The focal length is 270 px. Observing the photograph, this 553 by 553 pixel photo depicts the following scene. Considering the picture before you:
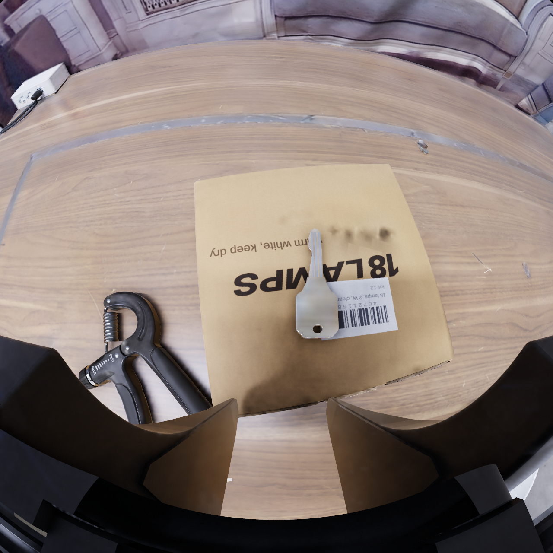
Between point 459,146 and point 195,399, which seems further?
point 459,146

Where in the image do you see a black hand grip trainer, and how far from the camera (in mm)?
(146,344), 201 mm

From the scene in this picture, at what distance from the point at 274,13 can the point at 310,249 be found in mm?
494

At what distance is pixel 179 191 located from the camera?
0.875 ft

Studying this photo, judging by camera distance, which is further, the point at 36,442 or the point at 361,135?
the point at 361,135

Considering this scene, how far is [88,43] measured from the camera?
0.306 meters

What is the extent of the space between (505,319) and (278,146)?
13.83 inches

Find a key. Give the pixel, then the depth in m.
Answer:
(317, 299), 0.148 m

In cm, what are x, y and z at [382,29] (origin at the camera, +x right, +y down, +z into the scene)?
(20.9, -48.8, 33.9)

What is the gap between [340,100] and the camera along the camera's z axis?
1.070ft

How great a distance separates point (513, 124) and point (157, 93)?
74.5 centimetres

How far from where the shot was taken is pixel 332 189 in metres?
0.175

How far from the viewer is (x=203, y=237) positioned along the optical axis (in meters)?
0.159

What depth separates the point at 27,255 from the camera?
0.776ft

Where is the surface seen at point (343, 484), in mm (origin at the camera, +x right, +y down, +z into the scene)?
(27, 85, 83)

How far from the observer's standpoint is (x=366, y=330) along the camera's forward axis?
15.1 centimetres

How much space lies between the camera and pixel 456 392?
0.218m

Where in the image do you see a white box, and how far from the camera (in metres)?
(53, 75), 0.308 metres

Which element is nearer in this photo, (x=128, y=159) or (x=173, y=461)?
(x=173, y=461)

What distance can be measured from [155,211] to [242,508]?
0.309 metres
